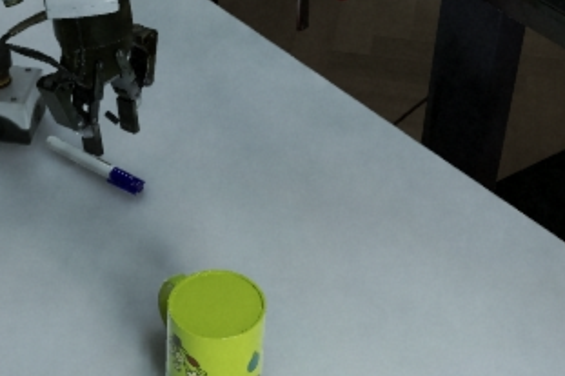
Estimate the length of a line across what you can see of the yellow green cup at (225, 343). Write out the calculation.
Real size ≈ 8.1 cm
Endpoints: (167, 343), (262, 343)
Size in pixels = 262 − 167 = 95 px
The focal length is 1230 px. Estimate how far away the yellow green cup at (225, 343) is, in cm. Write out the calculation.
Depth = focal length × real size ÷ size in pixels = 1230 × 8.1 ÷ 95 = 104.9 cm
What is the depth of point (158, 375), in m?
1.108
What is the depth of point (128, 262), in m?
1.225
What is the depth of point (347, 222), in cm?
130.0
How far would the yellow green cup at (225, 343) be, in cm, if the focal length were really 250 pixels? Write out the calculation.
Depth = focal length × real size ÷ size in pixels = 250 × 8.1 ÷ 95 = 21.3 cm
